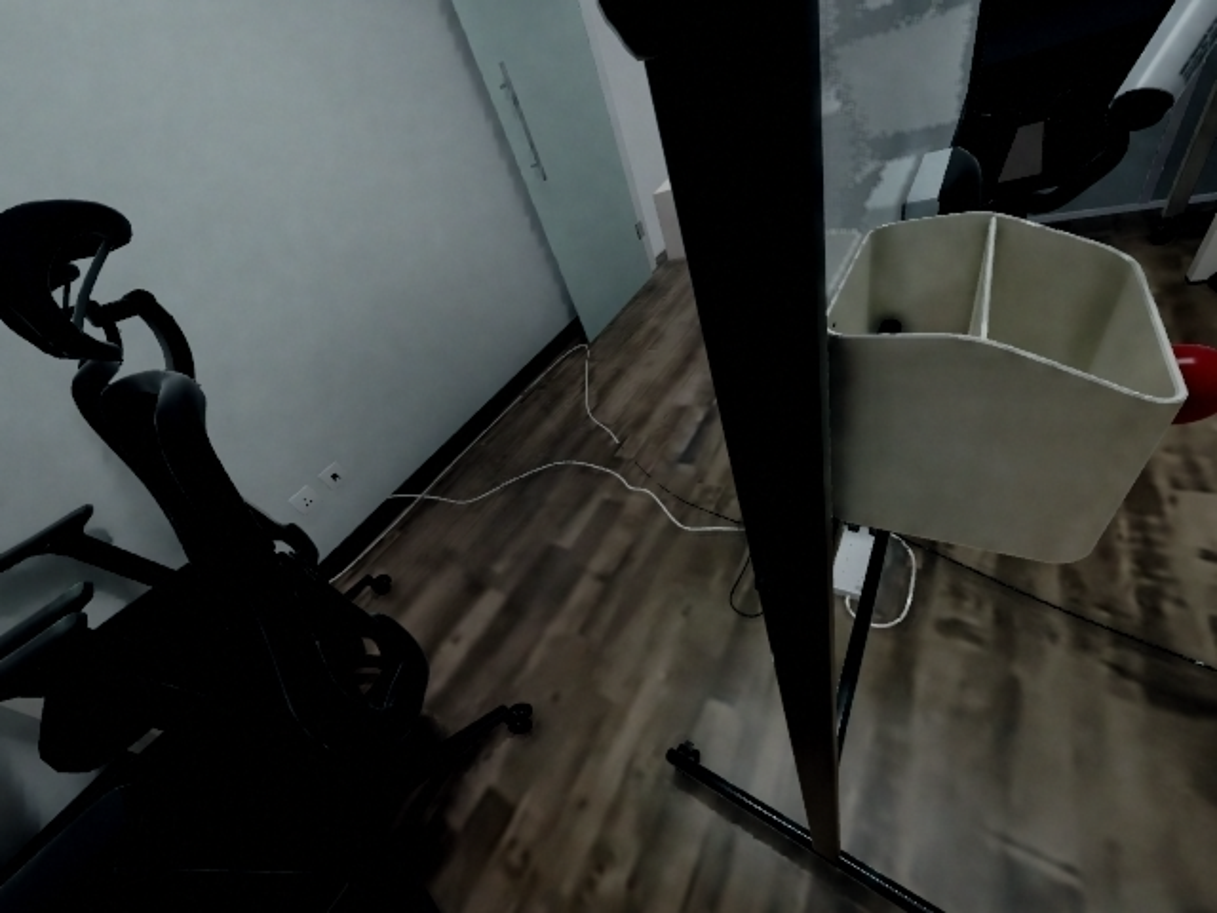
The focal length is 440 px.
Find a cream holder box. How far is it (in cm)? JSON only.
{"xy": [1056, 339], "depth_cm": 22.5}
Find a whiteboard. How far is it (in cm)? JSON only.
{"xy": [871, 90], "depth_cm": 20.0}
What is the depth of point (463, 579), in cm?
154.6
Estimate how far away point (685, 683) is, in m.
1.044
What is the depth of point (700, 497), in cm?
145.8
